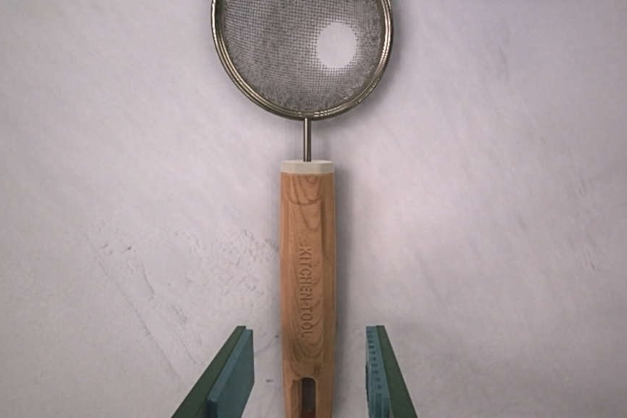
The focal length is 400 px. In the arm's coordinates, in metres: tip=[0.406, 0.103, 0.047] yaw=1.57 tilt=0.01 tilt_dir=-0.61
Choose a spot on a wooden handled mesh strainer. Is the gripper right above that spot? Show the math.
Wooden handled mesh strainer: at (309, 289)
Spot straight below the gripper: (313, 342)
Gap right in the image ~ -0.001 m
Gap up in the image ~ 0.024 m
Image right, in the arm's axes = (cos(yaw), sin(yaw)) = (cos(1.57), sin(1.57)) = (0.001, 1.000)
Image up, in the arm's axes = (-sin(yaw), cos(yaw)) = (-1.000, 0.001)
Move = gap right * image right + gap up * image up = -0.001 * (0.001, 1.000) + 0.024 * (-1.000, 0.001) = (-0.024, -0.001) m
Goal = tip + move = (0.406, 0.103) + (-0.024, -0.001) = (0.382, 0.102) m
Length of the move = sqrt((-0.024)**2 + (-0.001)**2) = 0.024 m
Lined up (within 0.02 m)? 0.024 >= 0.02, so no
